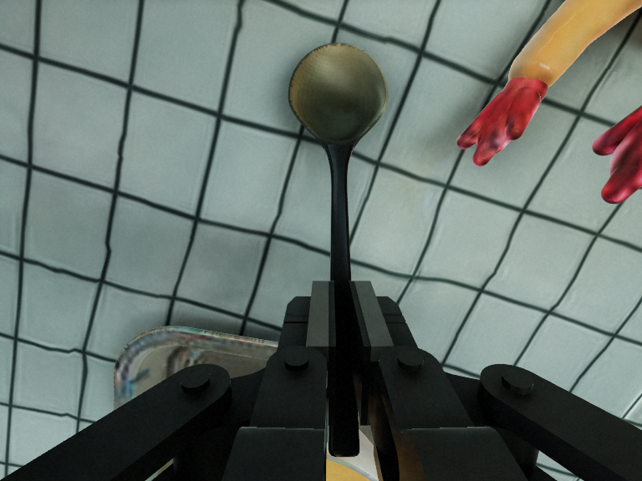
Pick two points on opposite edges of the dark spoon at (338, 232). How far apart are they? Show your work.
Real size ≈ 13.9 cm
Endpoints: (338, 42), (338, 456)
Apparent size = 456 − 42 = 414 px
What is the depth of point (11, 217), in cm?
16.6
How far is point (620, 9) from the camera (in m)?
0.115
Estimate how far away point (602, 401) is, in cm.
20.0
